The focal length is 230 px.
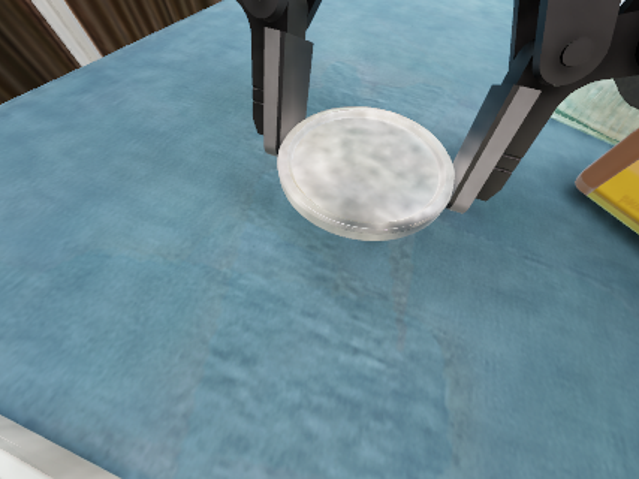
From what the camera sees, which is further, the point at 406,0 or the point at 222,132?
the point at 406,0

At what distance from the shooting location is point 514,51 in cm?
6.3

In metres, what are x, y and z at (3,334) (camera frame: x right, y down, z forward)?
(-0.132, 0.040, 0.108)

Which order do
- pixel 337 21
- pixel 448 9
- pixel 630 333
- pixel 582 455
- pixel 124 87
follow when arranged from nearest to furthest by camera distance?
pixel 582 455, pixel 630 333, pixel 124 87, pixel 337 21, pixel 448 9

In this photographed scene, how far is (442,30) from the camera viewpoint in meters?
0.308

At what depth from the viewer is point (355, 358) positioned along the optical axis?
0.101 metres

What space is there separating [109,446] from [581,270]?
0.237 m

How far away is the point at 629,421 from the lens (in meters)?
0.088

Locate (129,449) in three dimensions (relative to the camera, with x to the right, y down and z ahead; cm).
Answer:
(-6.7, 7.5, 8.7)

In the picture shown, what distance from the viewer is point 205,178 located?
0.156 m

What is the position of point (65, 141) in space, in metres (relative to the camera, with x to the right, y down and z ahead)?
(-0.172, -0.067, 0.172)

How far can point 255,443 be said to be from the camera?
3.44 inches

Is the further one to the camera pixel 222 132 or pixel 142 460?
pixel 222 132

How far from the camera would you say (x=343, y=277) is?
121mm

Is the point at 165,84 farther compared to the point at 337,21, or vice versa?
the point at 337,21

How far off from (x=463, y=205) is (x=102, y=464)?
152 millimetres

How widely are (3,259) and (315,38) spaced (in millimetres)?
329

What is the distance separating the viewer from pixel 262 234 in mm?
135

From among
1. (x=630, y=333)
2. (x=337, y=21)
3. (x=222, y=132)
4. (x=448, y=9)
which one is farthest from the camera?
(x=448, y=9)

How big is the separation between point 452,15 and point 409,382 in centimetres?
50.5

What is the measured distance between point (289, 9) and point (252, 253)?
0.099 meters

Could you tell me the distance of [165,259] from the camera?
0.413ft

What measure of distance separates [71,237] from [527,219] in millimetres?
269
